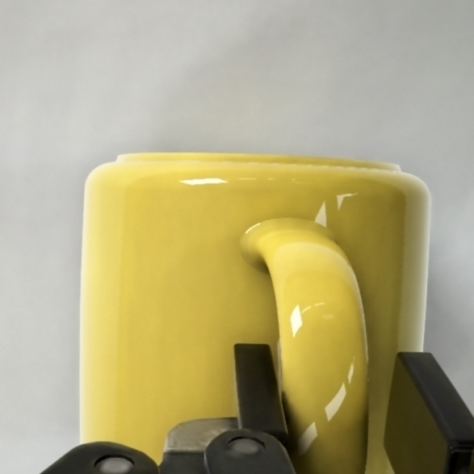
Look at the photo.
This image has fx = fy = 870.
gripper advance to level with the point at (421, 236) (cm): 3.9
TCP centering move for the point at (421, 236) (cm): right 2.6, up 2.0
